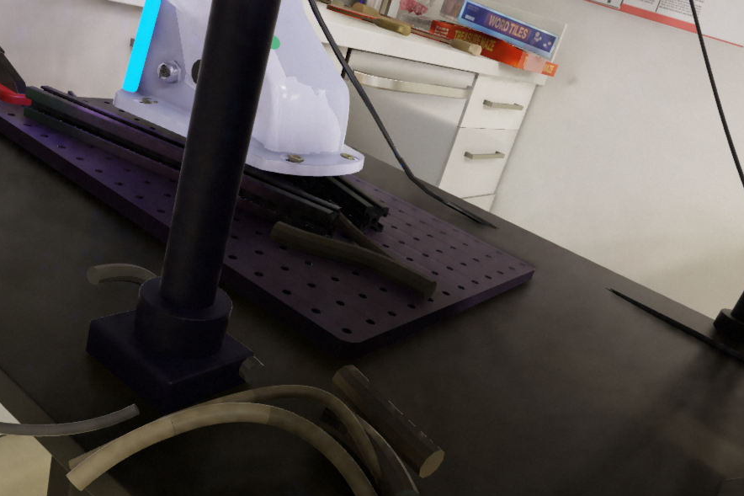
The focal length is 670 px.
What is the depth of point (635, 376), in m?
0.495
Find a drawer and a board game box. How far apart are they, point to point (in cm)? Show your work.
Drawer: pixel (466, 174), depth ≈ 212.5 cm
Board game box: pixel (480, 17), depth ≈ 182.5 cm
Offset in the image plane ≈ 37.0 cm
Depth offset = 212.5 − 182.5 = 30.0 cm
Straight-line distance = √(offset in the image plane² + depth offset²) = √(37.0² + 30.0²) = 47.6 cm
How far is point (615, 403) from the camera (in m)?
0.445
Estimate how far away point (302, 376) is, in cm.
36.4
